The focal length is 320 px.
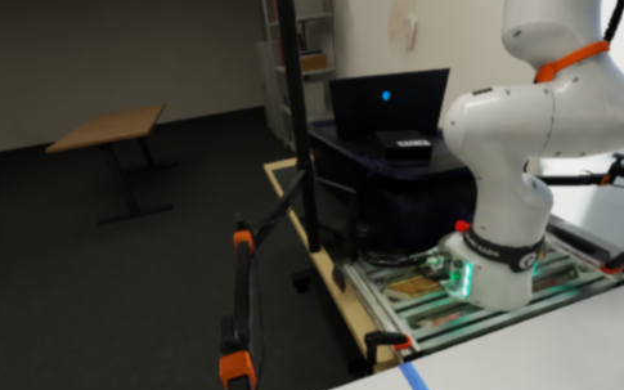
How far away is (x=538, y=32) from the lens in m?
0.458

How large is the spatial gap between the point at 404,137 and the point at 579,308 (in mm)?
530

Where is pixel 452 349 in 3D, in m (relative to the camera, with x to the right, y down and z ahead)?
(0.247, 0.275, 0.528)

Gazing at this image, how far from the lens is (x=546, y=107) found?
454 millimetres

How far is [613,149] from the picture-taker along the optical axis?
46.7cm

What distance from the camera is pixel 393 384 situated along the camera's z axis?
0.480 m

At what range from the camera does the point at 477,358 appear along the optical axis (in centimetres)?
50.8

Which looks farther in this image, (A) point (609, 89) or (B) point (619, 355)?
(B) point (619, 355)

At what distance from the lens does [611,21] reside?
482mm

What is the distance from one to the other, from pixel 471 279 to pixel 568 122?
0.984 ft

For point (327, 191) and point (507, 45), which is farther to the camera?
point (327, 191)

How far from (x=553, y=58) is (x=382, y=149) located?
40.6 cm

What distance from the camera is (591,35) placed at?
1.446 ft

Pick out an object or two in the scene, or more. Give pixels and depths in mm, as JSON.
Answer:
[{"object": "laptop", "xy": [377, 94], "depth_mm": 919}, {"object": "small black box", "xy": [404, 143], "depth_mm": 817}]

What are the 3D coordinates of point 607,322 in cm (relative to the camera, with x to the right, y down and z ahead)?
(52.9, 23.3, 55.0)

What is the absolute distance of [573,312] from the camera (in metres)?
0.577

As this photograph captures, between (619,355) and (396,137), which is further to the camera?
(396,137)

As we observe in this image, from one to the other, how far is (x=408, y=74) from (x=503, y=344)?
65.6 cm
